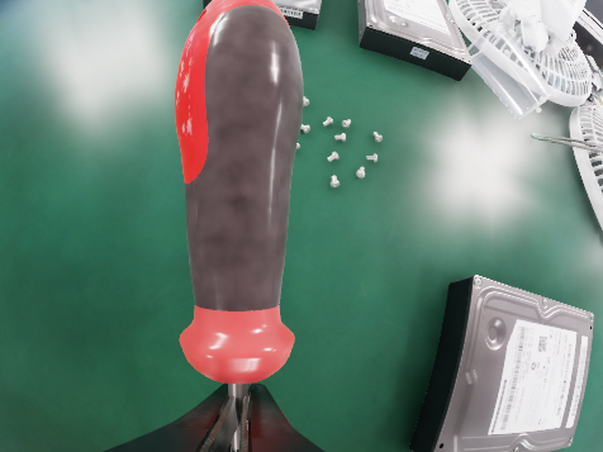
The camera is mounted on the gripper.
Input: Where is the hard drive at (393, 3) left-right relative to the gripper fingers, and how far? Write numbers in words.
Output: one hundred twenty-seven millimetres to the right
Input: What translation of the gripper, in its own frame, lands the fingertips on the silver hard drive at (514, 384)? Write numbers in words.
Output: one hundred forty-six millimetres to the right, forty-two millimetres down, twenty-nine millimetres forward
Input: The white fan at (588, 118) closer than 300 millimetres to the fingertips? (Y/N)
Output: N
